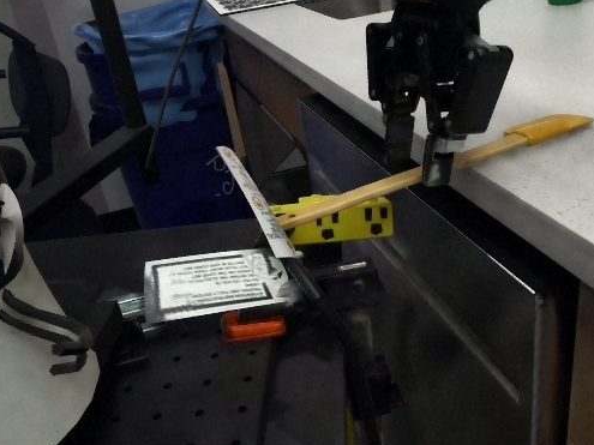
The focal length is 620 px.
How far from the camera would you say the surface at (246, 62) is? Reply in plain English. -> 1487mm from the camera.
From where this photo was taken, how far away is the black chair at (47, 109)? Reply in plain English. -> 1927mm from the camera.
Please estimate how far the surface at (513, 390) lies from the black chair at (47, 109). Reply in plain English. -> Estimated: 1783mm.
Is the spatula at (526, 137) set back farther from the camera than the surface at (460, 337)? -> no
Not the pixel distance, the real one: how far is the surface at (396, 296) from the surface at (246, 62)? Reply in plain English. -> About 930mm.
